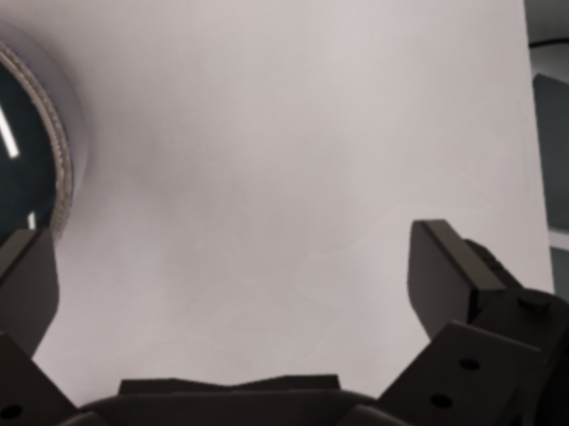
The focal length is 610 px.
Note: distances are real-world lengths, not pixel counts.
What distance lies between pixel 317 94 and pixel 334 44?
3.4cm

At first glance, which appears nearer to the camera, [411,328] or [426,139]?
[426,139]

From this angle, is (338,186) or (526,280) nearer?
(338,186)

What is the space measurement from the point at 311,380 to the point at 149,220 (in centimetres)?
33.7

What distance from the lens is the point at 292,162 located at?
0.405 metres

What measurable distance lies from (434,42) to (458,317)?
30.3 cm

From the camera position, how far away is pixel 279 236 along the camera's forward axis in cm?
42.4

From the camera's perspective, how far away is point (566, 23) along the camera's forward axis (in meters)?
0.712

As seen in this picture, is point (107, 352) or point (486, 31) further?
point (107, 352)

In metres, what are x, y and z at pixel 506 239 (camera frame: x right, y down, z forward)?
(0.155, 0.018, 0.440)

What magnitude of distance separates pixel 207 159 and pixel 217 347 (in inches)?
5.68

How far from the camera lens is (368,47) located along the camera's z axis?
0.383 m

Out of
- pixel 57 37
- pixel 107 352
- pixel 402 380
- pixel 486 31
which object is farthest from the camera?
pixel 107 352

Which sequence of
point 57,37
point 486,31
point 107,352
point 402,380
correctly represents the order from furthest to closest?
point 107,352, point 486,31, point 57,37, point 402,380

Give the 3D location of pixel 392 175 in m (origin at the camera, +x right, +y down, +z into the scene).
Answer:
(0.072, -0.026, 0.415)

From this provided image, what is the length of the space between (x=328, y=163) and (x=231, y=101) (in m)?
0.078

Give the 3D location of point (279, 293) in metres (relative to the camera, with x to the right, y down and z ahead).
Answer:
(-0.004, 0.057, 0.439)

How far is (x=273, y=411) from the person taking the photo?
0.080 m

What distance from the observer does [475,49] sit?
390 millimetres

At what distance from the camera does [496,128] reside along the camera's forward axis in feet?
1.346

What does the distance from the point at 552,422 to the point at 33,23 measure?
35.5cm

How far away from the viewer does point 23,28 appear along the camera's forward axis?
0.358 metres

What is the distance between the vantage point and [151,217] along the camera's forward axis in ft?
1.344
